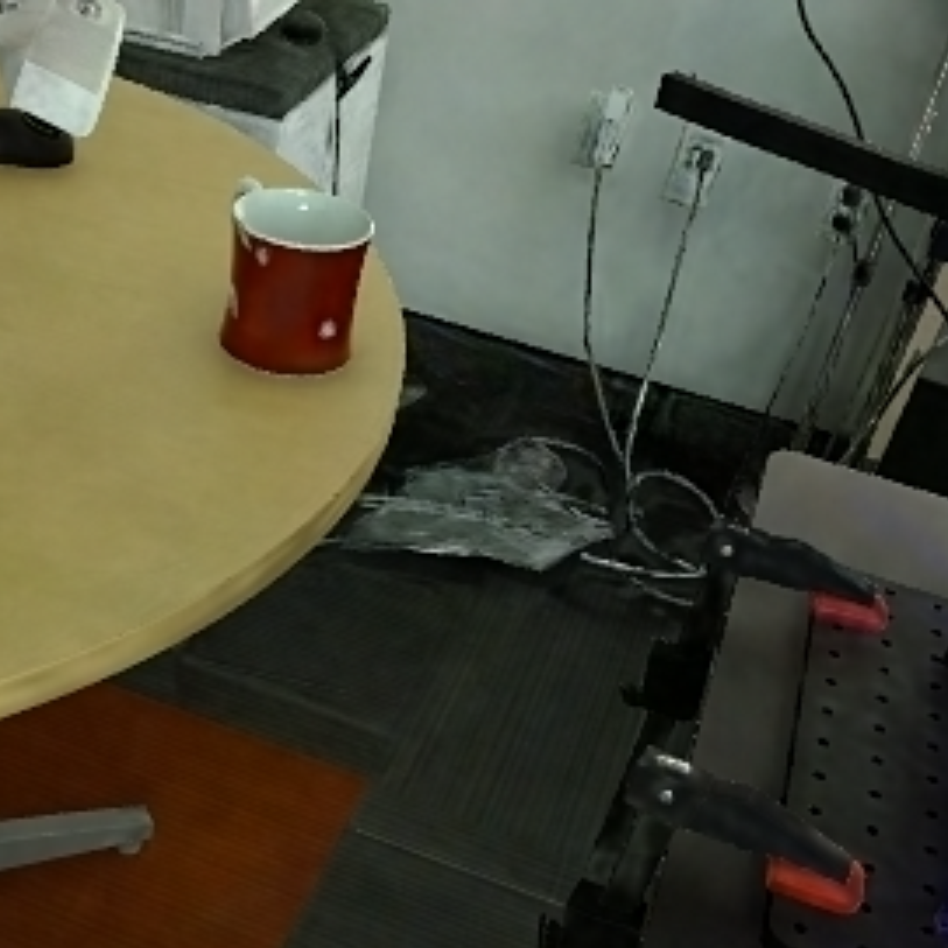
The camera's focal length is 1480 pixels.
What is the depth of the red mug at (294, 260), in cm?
102.1
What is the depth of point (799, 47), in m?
2.075
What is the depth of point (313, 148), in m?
2.072
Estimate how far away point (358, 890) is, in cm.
160.4
